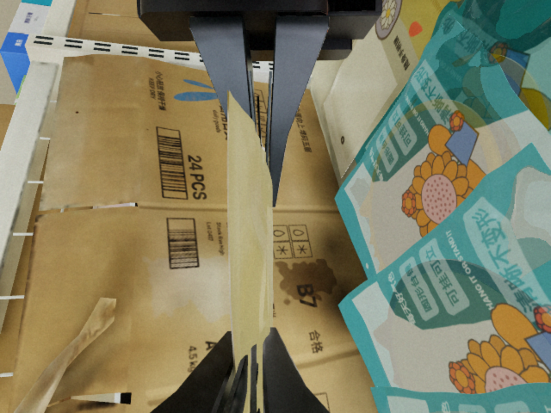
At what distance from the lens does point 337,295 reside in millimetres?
367

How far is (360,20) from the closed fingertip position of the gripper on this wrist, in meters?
0.14

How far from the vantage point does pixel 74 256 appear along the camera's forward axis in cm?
30.0

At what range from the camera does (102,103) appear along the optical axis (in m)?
0.40

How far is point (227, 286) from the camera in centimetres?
32.9

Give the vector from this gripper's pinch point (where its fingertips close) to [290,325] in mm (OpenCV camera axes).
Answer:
(19, 66, 231)

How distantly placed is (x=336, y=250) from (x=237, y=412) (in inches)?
13.40

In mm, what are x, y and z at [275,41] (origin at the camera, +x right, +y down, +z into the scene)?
(0, -63, 140)

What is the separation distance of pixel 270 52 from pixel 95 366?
0.24 m

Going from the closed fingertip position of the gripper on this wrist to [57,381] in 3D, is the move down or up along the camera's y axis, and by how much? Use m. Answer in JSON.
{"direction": "down", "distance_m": 0.065}

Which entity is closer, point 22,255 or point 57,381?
point 57,381

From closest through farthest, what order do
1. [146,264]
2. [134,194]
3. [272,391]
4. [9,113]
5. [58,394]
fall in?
1. [272,391]
2. [58,394]
3. [146,264]
4. [134,194]
5. [9,113]

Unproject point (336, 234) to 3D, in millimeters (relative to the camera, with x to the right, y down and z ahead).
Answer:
(67, 31, 410)

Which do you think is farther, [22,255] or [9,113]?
[9,113]

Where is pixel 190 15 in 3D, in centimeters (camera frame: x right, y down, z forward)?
(-3.2, -7.3, 14.0)

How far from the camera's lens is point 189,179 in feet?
1.24

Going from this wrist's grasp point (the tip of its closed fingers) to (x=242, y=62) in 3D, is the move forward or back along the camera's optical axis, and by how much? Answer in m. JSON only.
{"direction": "forward", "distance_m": 0.044}

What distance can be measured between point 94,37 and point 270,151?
0.48m

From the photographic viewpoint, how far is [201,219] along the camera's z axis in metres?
0.36

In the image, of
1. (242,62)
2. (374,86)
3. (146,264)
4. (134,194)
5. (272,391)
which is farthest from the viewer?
(374,86)

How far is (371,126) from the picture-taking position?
37.5 centimetres

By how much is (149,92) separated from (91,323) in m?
0.28

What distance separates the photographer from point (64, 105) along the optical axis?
387 millimetres

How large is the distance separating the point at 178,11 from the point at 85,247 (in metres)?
0.23

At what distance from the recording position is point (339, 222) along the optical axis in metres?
0.42

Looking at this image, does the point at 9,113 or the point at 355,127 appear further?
the point at 9,113

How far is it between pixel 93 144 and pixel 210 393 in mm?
358
